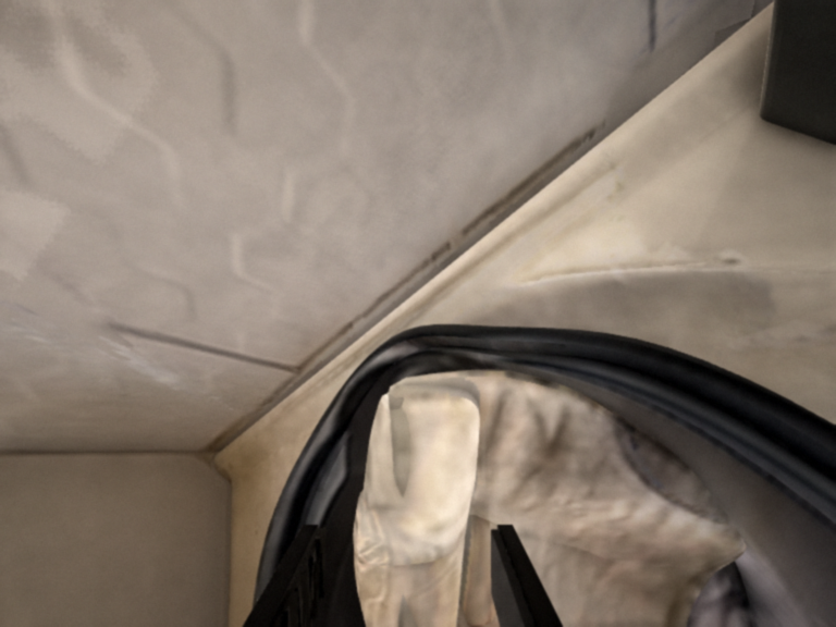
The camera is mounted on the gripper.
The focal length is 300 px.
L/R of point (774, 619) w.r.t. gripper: right
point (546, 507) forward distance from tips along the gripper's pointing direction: 3 centimeters
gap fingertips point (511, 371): 9 centimeters
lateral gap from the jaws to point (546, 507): right 7 centimeters
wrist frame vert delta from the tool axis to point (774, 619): down 4 centimeters
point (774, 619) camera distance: 14 centimeters
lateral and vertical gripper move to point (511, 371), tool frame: right 5 centimeters, up 8 centimeters
